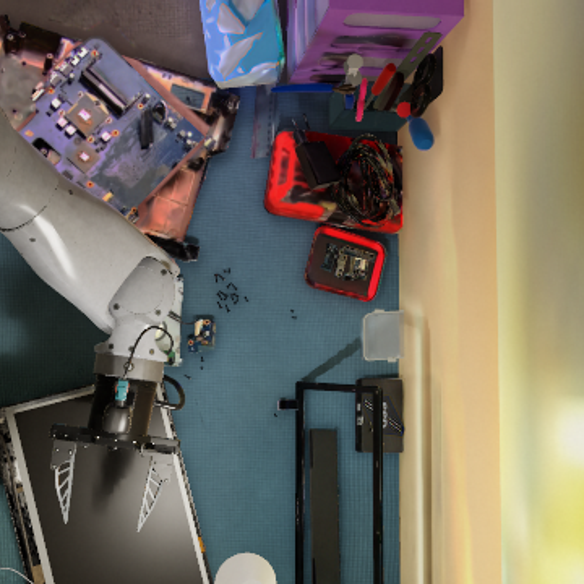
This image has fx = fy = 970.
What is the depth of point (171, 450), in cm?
108.1
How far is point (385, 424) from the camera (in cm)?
128.1
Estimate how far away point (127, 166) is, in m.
1.25
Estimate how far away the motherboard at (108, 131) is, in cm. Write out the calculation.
Actual span ≈ 19.0 cm
Edges: (51, 76), (160, 181)
Span in the image = √((160 - 51)² + (181 - 76)²) = 151 px
Depth = focal length · actual span / span in the image = 970 · 19.0 / 151 = 122.1 cm
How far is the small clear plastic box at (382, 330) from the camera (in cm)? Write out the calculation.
Actual span ≈ 6.5 cm
Edges: (382, 310), (382, 359)
Span in the image = 359 - 310 = 49 px
Depth = focal length · actual span / span in the image = 970 · 6.5 / 49 = 128.7 cm
